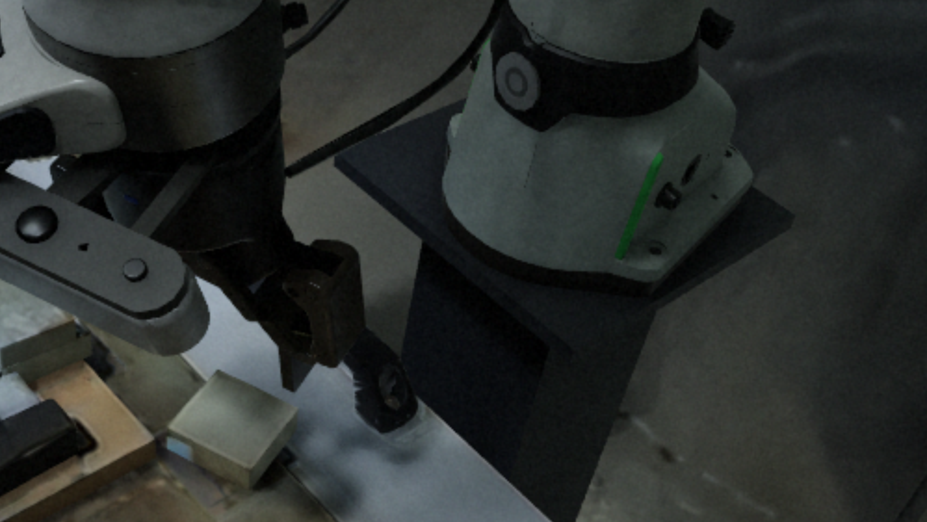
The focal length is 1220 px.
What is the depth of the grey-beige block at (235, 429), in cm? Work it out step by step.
True span ≈ 5.5 cm
Edge pixels: (186, 404), (278, 452)
Apparent span = √((278 - 186)² + (452 - 404)²) = 104 px
Depth = focal length · true span / apparent span = 1220 · 5.5 / 104 = 64.5 cm
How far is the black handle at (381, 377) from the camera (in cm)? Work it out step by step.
True span ≈ 3.1 cm
Edge pixels: (353, 389), (404, 368)
Apparent span = √((404 - 353)² + (389 - 368)²) = 55 px
Depth = focal length · true span / apparent span = 1220 · 3.1 / 55 = 68.8 cm
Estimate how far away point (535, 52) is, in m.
0.677
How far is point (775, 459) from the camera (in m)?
1.758
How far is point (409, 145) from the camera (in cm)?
84.9
